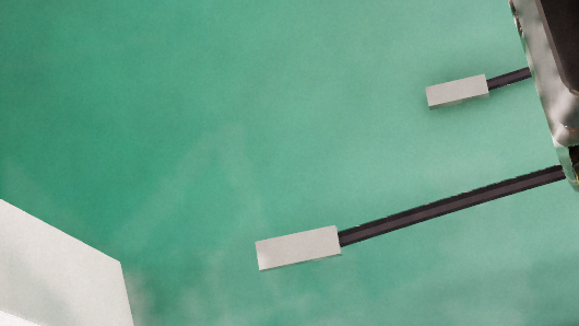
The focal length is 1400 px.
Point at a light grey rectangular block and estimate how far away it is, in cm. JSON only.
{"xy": [290, 252], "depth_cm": 27.8}
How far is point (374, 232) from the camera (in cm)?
27.8
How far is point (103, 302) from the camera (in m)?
0.339
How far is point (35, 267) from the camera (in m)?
0.295
